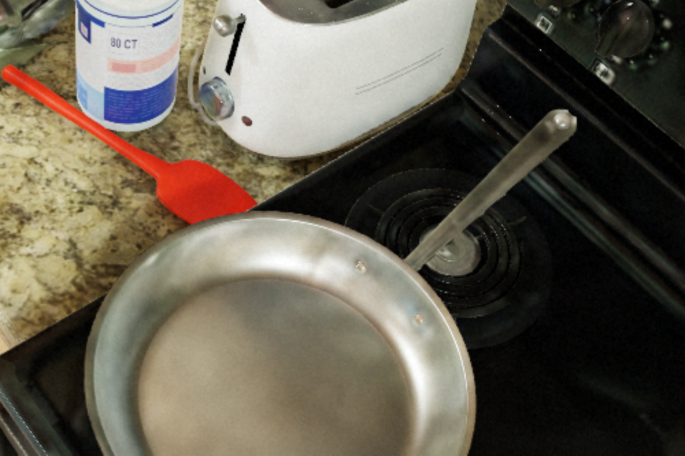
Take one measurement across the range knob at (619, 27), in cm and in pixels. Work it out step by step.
True span ≈ 4.7 cm
Opposite edges: (598, 27), (654, 27)
Apparent span = 654 - 598 = 56 px
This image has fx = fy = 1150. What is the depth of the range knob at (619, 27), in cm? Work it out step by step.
Depth = focal length * true span / apparent span = 1150 * 4.7 / 56 = 96.5 cm
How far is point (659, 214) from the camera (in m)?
1.06
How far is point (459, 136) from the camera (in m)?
1.18
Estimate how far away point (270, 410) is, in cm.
94.9
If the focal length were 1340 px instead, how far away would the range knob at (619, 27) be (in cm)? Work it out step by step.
Depth = focal length * true span / apparent span = 1340 * 4.7 / 56 = 112.5 cm
